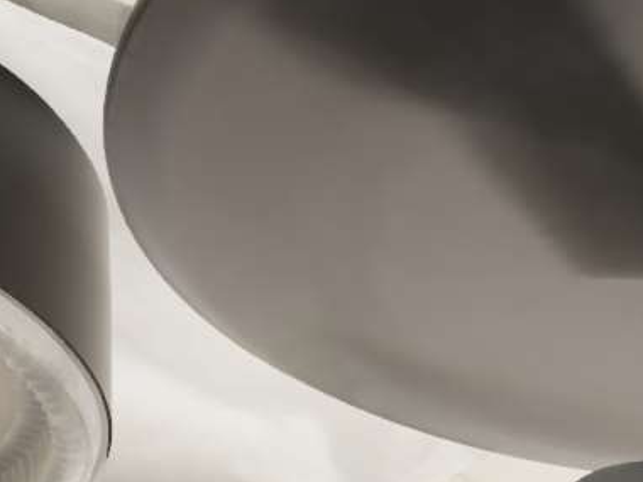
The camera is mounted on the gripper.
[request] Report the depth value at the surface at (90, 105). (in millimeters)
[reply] 268 millimeters from the camera.
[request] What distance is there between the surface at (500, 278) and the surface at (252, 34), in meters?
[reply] About 0.041 meters apart.
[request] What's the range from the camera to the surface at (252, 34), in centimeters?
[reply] Estimated at 14.6 centimeters.
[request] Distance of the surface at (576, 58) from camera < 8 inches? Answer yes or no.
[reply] yes
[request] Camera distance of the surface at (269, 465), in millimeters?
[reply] It's 380 millimeters away.
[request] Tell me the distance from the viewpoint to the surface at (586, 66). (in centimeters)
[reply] It's roughly 14.0 centimeters from the lens.
